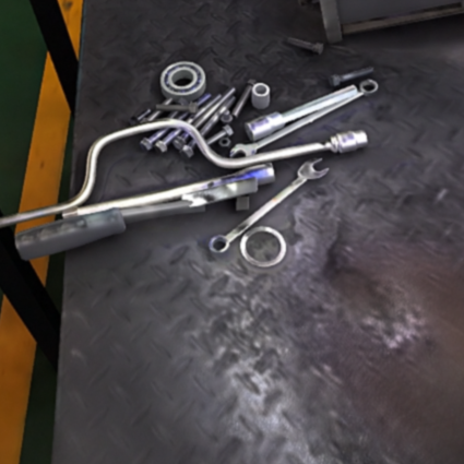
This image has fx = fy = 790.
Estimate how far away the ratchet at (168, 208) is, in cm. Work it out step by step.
Real span ≈ 24.3 cm
Opposite edges: (16, 244), (257, 188)
Apparent span = √((257 - 16)² + (244 - 188)²) = 247 px
Depth = focal length · real span / apparent span = 790 · 24.3 / 247 = 77.7 cm
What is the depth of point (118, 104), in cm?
90.7
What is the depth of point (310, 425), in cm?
67.6
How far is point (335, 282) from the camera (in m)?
0.75
